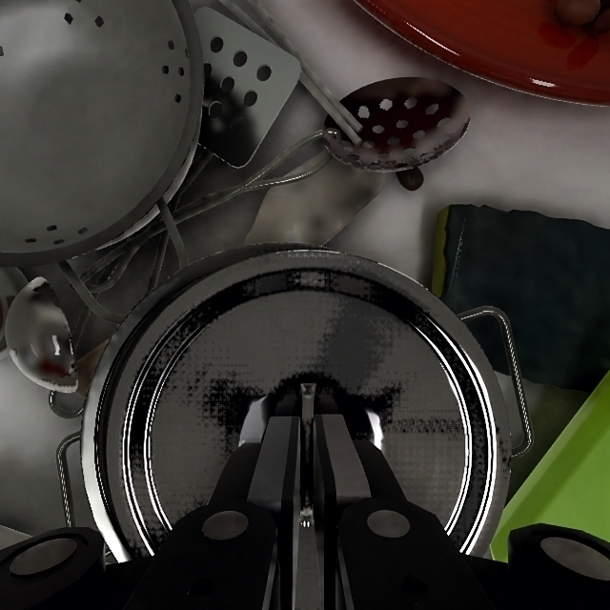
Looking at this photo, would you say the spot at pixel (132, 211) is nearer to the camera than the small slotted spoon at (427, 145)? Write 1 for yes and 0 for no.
1
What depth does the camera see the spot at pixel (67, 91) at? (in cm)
Around 12.5 centimetres.
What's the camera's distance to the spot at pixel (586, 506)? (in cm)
It's roughly 10.4 centimetres from the lens.
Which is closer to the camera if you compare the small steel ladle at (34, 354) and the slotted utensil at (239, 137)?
The closer one is the small steel ladle.
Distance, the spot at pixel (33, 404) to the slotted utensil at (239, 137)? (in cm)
It comes to 11.9 centimetres.
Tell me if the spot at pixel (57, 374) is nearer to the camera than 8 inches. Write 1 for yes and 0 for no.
1
